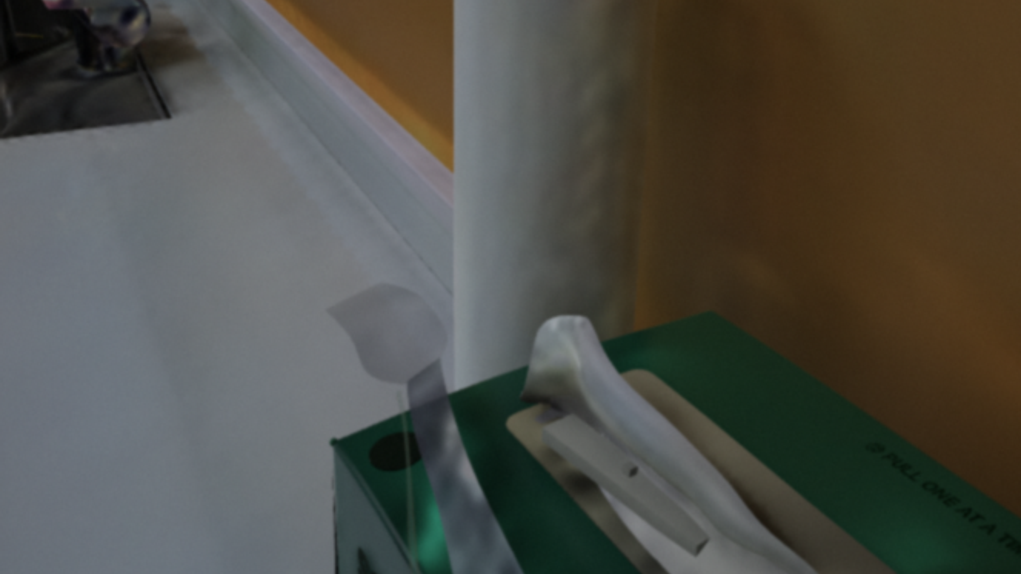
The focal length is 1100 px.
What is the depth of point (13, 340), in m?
0.47
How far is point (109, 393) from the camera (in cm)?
44.2
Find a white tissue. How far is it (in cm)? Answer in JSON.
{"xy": [660, 514], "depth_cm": 19.9}
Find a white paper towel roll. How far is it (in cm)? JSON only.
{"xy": [523, 151], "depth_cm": 30.0}
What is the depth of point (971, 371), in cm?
27.3
